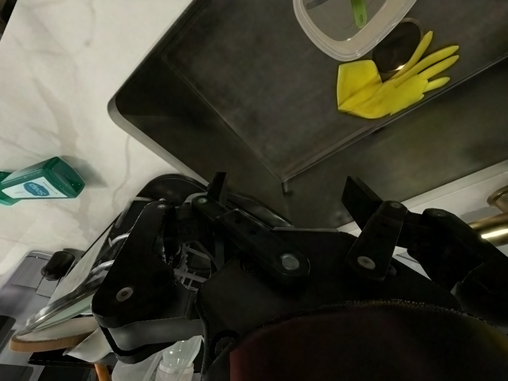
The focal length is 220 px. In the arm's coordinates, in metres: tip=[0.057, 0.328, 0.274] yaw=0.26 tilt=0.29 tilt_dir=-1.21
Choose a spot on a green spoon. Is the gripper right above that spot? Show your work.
Green spoon: pixel (356, 5)
Where the gripper would land: (260, 60)
Offset right in the picture ≈ 0.148 m
Offset up in the picture ≈ 0.085 m
Picture right, in the arm's axes = (cos(yaw), sin(yaw)) = (cos(0.26), sin(0.26)) = (0.966, 0.257)
Picture up, in the arm's axes = (-sin(yaw), cos(yaw)) = (-0.257, 0.966)
Move = offset right × picture right + offset up × picture up = 0.148 × (0.966, 0.257) + 0.085 × (-0.257, 0.966) = (0.121, 0.120) m
New position = tip + move = (0.057, 0.328) + (0.121, 0.120) = (0.178, 0.448) m
Length of the move = √(0.121² + 0.120²) = 0.170 m
Lined up (within 0.02 m)? 0.170 ≥ 0.02, so no
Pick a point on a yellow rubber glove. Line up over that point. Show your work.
Yellow rubber glove: pixel (367, 100)
Where the gripper would land: (260, 60)
Offset right in the picture ≈ 0.228 m
Offset up in the picture ≈ -0.066 m
Picture right, in the arm's axes = (cos(yaw), sin(yaw)) = (cos(0.26), sin(0.26)) = (0.966, 0.257)
Picture up, in the arm's axes = (-sin(yaw), cos(yaw)) = (-0.257, 0.966)
Move = offset right × picture right + offset up × picture up = 0.228 × (0.966, 0.257) + (-0.066) × (-0.257, 0.966) = (0.237, -0.005) m
New position = tip + move = (0.057, 0.328) + (0.237, -0.005) = (0.294, 0.323) m
Length of the move = √(0.237² + (-0.005)²) = 0.237 m
Lined up before the move (within 0.02 m)? 0.237 ≥ 0.02, so no
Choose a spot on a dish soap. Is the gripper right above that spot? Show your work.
Dish soap: pixel (46, 179)
Where the gripper would land: (260, 60)
Offset right in the picture ≈ -0.261 m
Offset up in the picture ≈ -0.065 m
Picture right, in the arm's axes = (cos(yaw), sin(yaw)) = (cos(0.26), sin(0.26)) = (0.966, 0.257)
Picture up, in the arm's axes = (-sin(yaw), cos(yaw)) = (-0.257, 0.966)
Move = offset right × picture right + offset up × picture up = -0.261 × (0.966, 0.257) + (-0.065) × (-0.257, 0.966) = (-0.235, -0.130) m
New position = tip + move = (0.057, 0.328) + (-0.235, -0.130) = (-0.178, 0.198) m
Length of the move = √((-0.235)² + (-0.130)²) = 0.269 m
Lined up (within 0.02 m)? 0.269 ≥ 0.02, so no
